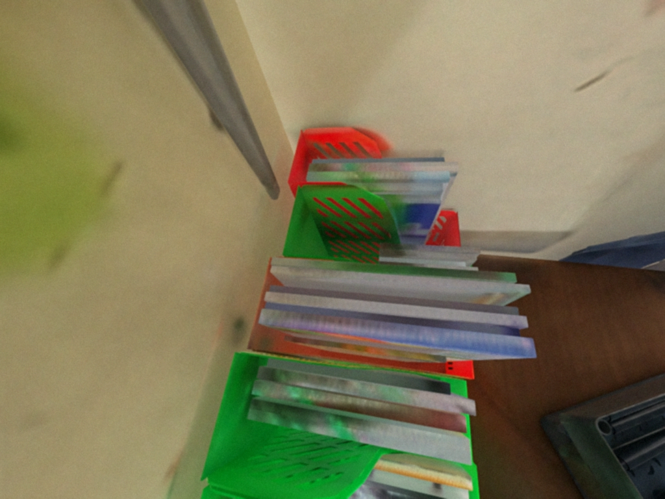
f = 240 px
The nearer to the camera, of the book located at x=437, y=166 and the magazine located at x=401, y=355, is the magazine.
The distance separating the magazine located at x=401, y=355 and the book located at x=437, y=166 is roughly 25.2 centimetres.
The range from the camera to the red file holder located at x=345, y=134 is 33.6 centimetres.
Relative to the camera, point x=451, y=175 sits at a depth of 33.5 centimetres.
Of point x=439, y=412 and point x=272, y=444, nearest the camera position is point x=439, y=412.
